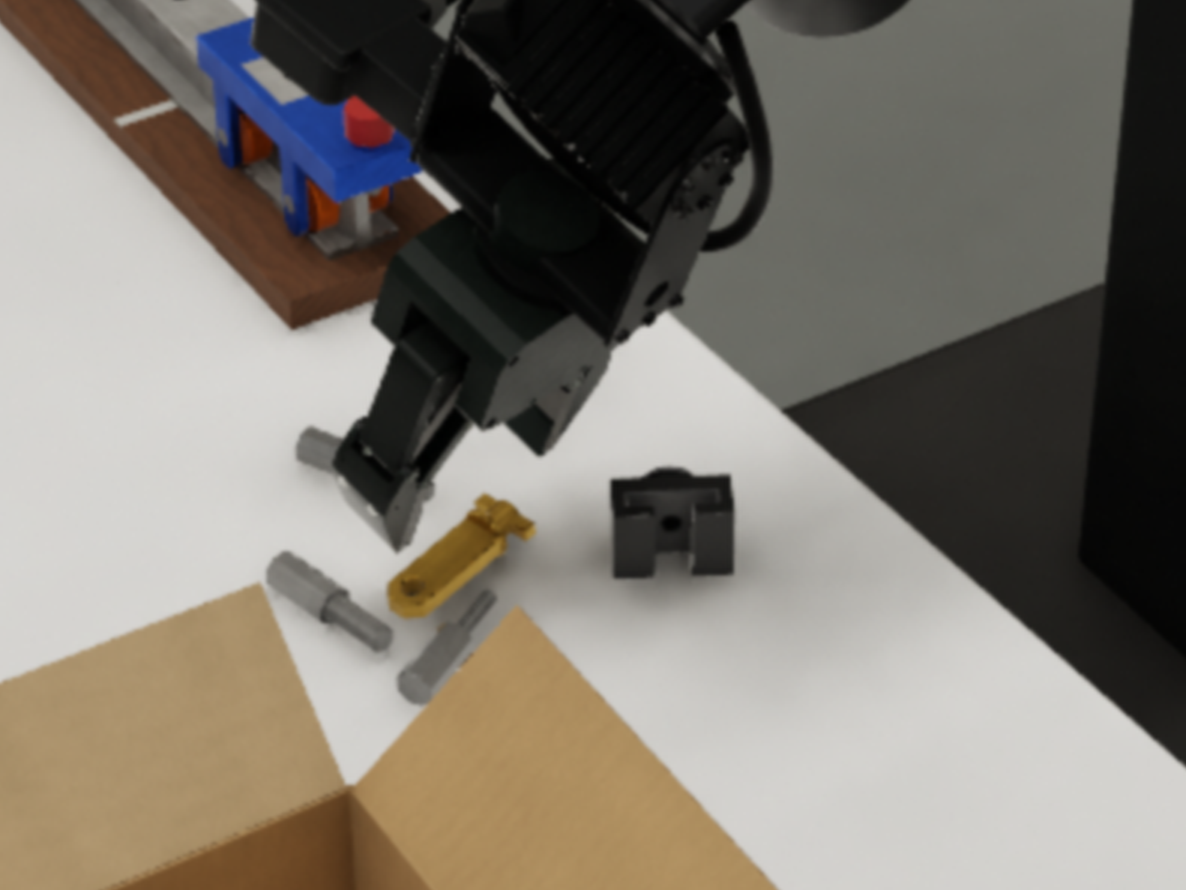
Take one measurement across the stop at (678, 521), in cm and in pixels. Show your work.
True span ≈ 4.4 cm
Edges: (611, 521), (733, 521)
Apparent span = 733 − 611 = 122 px
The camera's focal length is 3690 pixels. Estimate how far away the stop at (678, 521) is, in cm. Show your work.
Depth = focal length × true span ÷ apparent span = 3690 × 4.4 ÷ 122 = 133.1 cm
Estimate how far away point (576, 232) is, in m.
1.201
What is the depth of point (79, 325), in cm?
145.4
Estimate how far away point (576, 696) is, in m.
1.079
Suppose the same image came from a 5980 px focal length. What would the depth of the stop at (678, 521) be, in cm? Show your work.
Depth = focal length × true span ÷ apparent span = 5980 × 4.4 ÷ 122 = 215.7 cm
